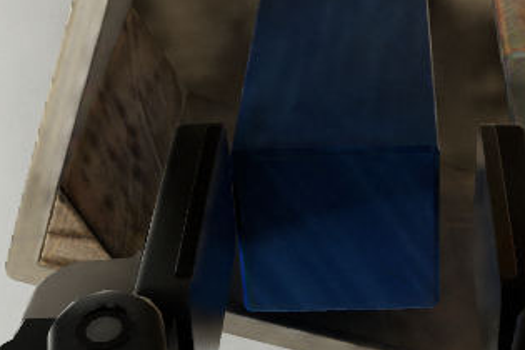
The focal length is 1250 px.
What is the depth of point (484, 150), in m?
0.16
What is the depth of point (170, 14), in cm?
22.4
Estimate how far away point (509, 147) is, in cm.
16.2
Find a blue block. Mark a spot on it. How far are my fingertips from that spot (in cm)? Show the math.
Where the fingertips would meet: at (352, 174), depth ≈ 17.5 cm
Blue block: at (310, 97), depth ≈ 18.2 cm
Forward = object depth − fingertip depth = 18.2 − 17.5 = 0.7 cm
Right of the fingertips ≈ -0.6 cm
Down from the fingertips ≈ -1.1 cm
Total distance = √(forward² + right² + down²) = √(0.7² + (-0.6)² + (-1.1)²) = 1.4 cm
